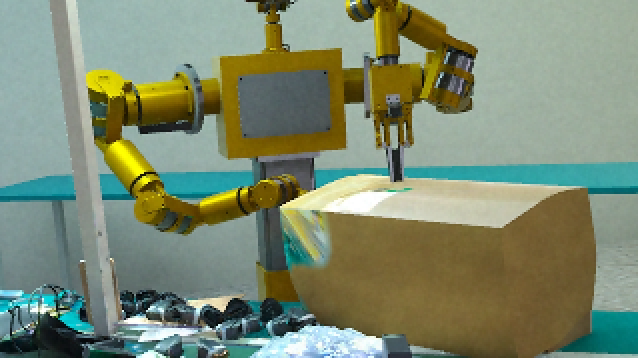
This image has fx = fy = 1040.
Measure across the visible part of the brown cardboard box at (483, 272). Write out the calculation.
Physical size ≈ 63.1 cm
Opposite edges: (286, 261), (595, 279)
Size in pixels = √((595 − 286)² + (279 − 261)²) = 310 px
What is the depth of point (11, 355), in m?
2.21
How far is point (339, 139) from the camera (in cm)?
263.9
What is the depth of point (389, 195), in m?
2.08
